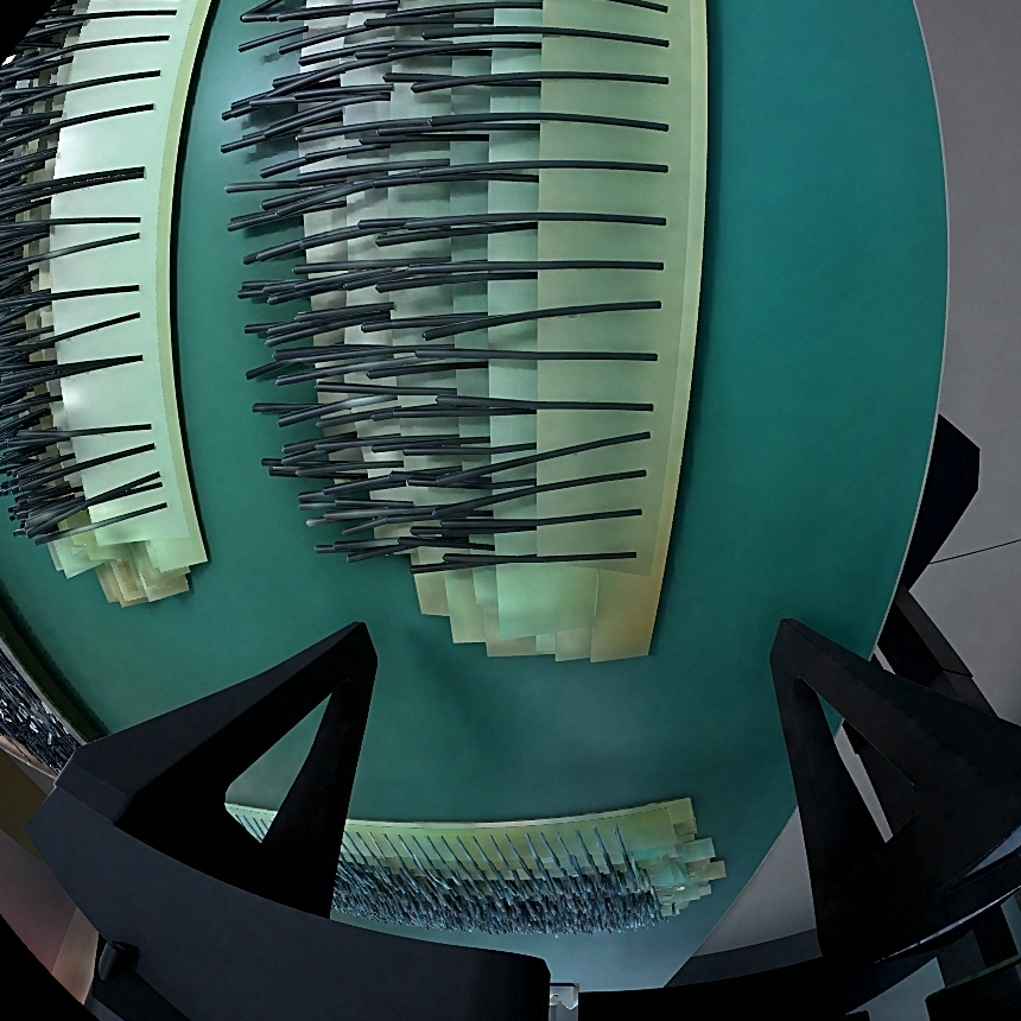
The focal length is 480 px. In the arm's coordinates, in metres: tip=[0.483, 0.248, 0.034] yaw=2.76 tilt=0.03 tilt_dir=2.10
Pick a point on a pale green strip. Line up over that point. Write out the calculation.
Pale green strip: pixel (631, 395)
Going straight down, the gripper lands at: (571, 619)
Gap right in the picture: about 0.012 m
Gap up in the picture: about 0.058 m
Picture right, in the arm's axes = (cos(yaw), sin(yaw)) = (cos(2.76), sin(2.76)) = (-0.928, 0.372)
Picture up, in the arm's axes = (-sin(yaw), cos(yaw)) = (-0.372, -0.928)
Move = gap right * picture right + gap up * picture up = 0.012 * (-0.928, 0.372) + 0.058 * (-0.372, -0.928) = (-0.033, -0.049) m
Target = tip + move = (0.483, 0.248) + (-0.033, -0.049) = (0.450, 0.199) m
Length of the move = sqrt((-0.033)^2 + (-0.049)^2) = 0.059 m
Lined up already (within 0.02 m)? 0.059 >= 0.02, so no
